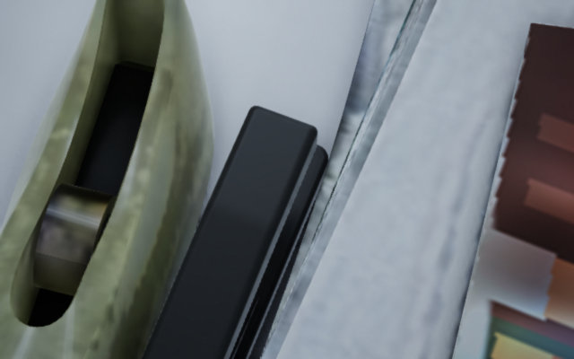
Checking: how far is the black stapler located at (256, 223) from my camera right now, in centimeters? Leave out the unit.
58.5

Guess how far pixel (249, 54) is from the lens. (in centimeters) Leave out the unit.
68.1

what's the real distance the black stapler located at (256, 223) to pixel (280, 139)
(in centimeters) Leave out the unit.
3.4

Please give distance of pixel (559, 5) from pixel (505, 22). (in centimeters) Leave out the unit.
2.1

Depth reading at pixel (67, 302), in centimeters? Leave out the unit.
60.7

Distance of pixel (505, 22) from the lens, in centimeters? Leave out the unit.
58.5

